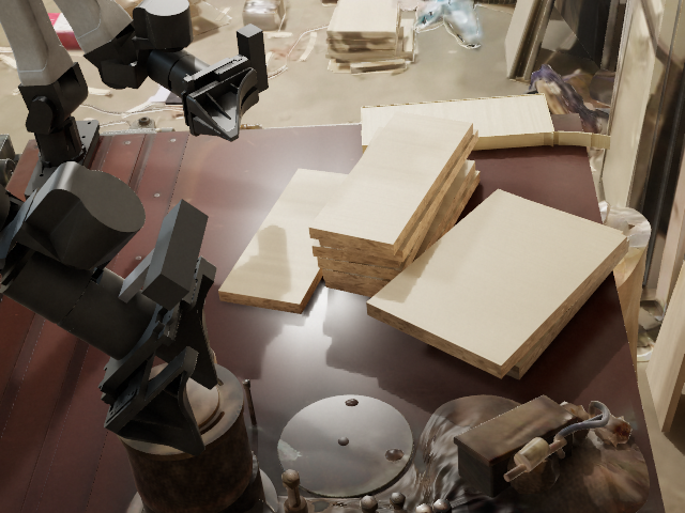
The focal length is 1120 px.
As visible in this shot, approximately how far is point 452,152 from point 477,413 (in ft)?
1.24

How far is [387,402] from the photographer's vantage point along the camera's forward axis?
1233mm

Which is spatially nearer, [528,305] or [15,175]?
[528,305]

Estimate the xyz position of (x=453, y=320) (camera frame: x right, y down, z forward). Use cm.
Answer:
(12.3, 7.1, 124.2)

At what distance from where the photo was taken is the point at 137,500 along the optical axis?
3.778 feet

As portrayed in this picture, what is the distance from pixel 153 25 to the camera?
55.69 inches

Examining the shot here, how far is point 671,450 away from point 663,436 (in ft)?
0.14

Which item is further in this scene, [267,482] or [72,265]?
[267,482]

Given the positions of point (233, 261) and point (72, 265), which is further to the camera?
point (233, 261)

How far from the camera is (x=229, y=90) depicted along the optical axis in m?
1.42

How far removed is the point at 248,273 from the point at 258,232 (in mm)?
85

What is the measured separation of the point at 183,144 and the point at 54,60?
0.802ft

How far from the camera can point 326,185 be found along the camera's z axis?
5.074 feet

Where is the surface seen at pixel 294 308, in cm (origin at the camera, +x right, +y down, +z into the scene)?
(-5.8, 6.3, 135.9)

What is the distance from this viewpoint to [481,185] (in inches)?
60.80

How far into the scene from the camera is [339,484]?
44.99 inches

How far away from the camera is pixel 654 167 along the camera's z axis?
2.61 m
